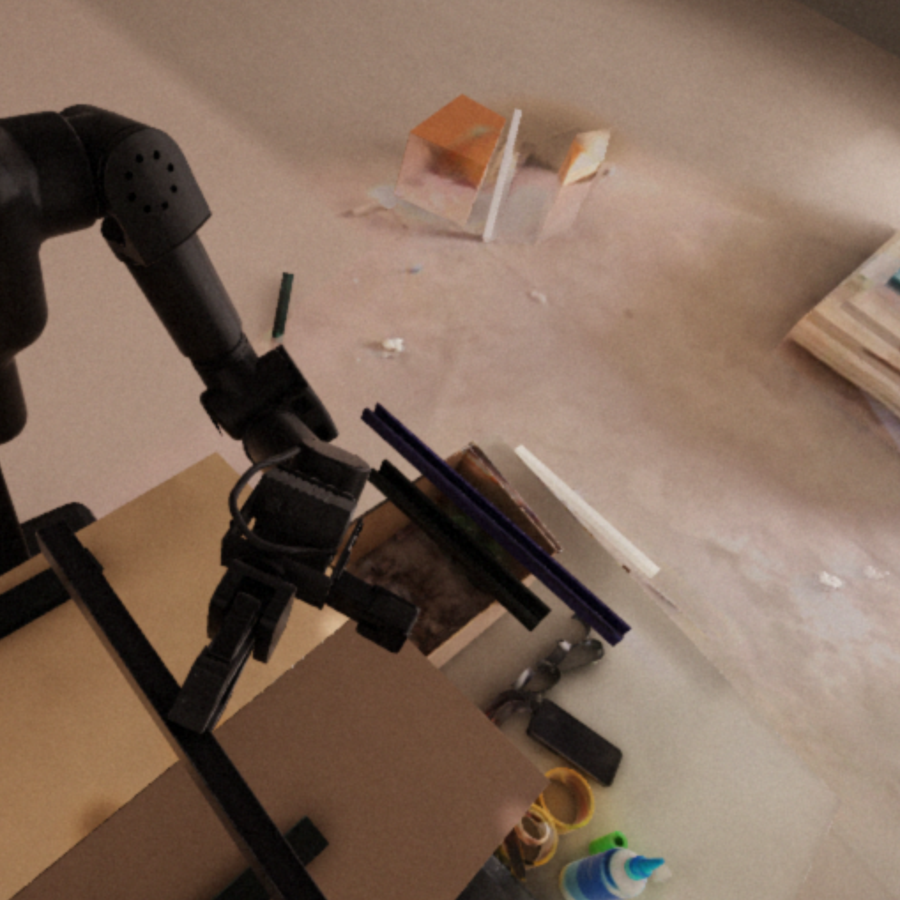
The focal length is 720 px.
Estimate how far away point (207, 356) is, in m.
0.851
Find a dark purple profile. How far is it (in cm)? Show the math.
Pixel: (389, 425)
Edge pixels: (365, 408), (623, 638)
Apparent size = √((623 - 365)² + (638 - 408)²) = 346 px
Real size ≈ 51.8 cm
Depth = focal length × real size / apparent size = 720 × 51.8 / 346 = 107.8 cm
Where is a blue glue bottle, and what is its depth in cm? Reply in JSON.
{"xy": [616, 877], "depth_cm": 90.1}
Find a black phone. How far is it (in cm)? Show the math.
Pixel: (572, 745)
Edge pixels: (533, 714), (616, 773)
Apparent size = √((616 - 533)² + (773 - 714)²) = 102 px
Real size ≈ 15.3 cm
Depth = focal length × real size / apparent size = 720 × 15.3 / 102 = 108.0 cm
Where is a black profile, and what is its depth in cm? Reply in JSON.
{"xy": [253, 826], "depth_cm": 48.7}
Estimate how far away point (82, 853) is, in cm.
70.8
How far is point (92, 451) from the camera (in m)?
2.113
